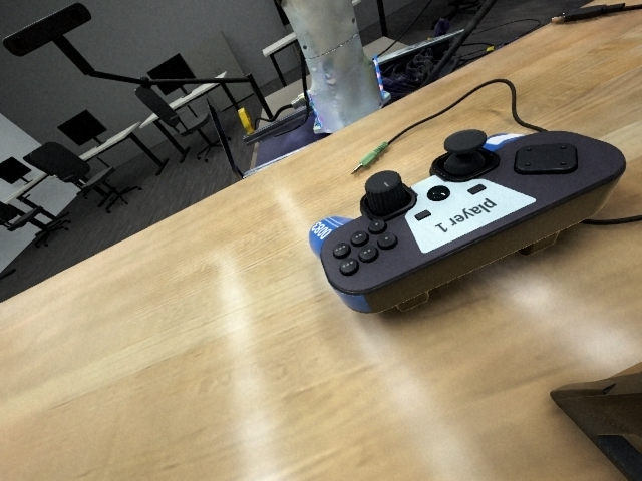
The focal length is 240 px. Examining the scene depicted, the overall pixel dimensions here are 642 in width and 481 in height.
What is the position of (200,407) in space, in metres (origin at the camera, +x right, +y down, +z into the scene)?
(-0.072, 0.100, 0.143)

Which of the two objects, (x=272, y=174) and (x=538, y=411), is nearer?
(x=538, y=411)

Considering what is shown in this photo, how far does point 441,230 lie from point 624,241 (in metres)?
0.091

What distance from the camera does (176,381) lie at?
0.161m

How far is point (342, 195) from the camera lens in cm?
22.4

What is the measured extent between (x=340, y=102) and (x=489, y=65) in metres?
0.268

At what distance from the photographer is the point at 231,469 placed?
11.6cm

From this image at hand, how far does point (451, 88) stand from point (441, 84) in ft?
0.073

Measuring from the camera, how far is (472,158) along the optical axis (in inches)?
4.86

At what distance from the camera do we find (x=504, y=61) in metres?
0.270

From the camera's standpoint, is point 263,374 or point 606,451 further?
point 263,374

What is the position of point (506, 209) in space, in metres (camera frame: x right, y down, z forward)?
(0.080, -0.013, 0.103)

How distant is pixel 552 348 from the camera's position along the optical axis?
10.0cm

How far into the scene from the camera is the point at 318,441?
4.32 inches

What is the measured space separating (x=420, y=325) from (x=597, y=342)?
0.215 ft

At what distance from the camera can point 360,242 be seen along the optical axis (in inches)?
4.72

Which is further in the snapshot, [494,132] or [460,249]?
[494,132]
